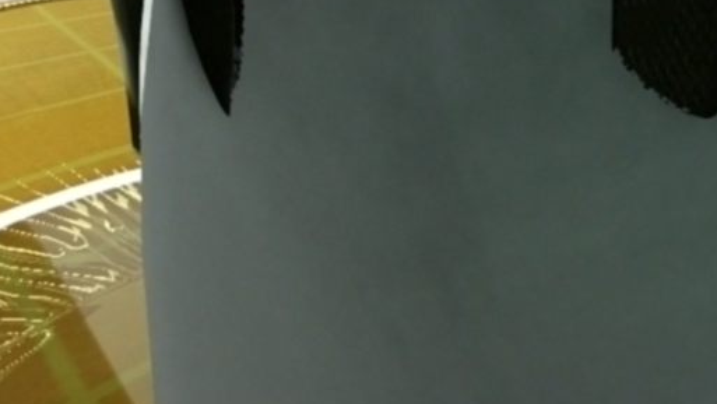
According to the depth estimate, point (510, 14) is 9.2cm from the camera.
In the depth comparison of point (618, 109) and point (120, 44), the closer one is point (120, 44).
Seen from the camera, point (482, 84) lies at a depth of 8.9cm.
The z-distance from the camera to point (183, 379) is 2.3cm.
